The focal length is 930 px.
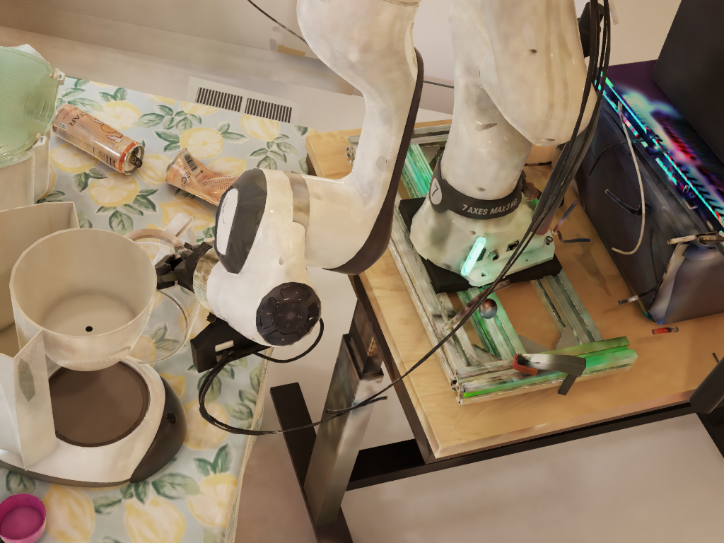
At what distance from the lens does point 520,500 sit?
2.125 metres

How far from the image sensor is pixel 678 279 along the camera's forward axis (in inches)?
51.80

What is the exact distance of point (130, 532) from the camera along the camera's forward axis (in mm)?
1145

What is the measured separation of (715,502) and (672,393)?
1.026 metres

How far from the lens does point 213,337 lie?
1.069 metres

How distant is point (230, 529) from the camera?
1.262 meters

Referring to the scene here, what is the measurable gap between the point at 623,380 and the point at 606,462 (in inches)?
37.76

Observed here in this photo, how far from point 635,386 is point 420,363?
396mm

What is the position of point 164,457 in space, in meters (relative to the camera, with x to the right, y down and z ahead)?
(-0.255, 0.240, 1.197)

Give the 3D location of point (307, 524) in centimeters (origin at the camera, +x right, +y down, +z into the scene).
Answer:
(-11.6, 54.5, 199.7)

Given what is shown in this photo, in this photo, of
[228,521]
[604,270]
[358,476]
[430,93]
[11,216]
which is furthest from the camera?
[430,93]

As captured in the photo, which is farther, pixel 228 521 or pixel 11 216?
pixel 228 521

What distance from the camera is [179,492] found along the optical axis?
3.902 feet

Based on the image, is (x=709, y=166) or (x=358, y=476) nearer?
(x=709, y=166)

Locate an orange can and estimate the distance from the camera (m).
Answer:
[192, 172], 1.494 m

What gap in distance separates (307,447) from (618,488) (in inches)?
29.25

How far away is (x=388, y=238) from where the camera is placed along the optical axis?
0.993 m

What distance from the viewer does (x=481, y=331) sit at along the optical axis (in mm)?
1337
